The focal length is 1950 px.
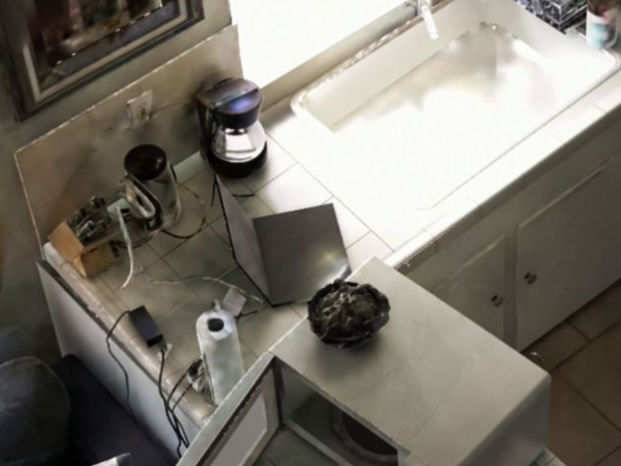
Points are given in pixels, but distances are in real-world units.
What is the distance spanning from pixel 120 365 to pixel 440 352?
3.084 ft

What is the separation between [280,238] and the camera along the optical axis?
16.304 ft

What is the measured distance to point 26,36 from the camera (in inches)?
177.11

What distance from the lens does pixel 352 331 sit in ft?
14.20

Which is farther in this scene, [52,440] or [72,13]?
[52,440]

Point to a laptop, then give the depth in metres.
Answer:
(267, 255), 4.938 metres

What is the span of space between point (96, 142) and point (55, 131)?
0.495ft

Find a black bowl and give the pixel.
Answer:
[350, 315]

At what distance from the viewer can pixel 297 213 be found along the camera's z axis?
5.02 metres

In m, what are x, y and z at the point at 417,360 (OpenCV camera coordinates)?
(0.238, 0.284, 4.350)

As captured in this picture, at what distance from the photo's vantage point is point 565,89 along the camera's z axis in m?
5.49

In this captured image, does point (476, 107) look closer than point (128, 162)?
No

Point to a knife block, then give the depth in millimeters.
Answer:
(76, 237), 4809 millimeters

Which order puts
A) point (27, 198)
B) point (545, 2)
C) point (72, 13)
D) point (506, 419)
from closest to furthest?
point (506, 419), point (72, 13), point (27, 198), point (545, 2)

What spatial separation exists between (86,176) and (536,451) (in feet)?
4.43

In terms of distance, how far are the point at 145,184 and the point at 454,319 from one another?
0.94m

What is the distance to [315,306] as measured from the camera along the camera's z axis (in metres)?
4.39

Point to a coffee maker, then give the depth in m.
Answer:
(244, 146), 5.041 m

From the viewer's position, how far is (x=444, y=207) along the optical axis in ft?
16.45

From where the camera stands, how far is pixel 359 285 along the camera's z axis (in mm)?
4395

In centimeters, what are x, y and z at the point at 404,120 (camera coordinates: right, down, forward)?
(26.2, -31.2, 545.5)
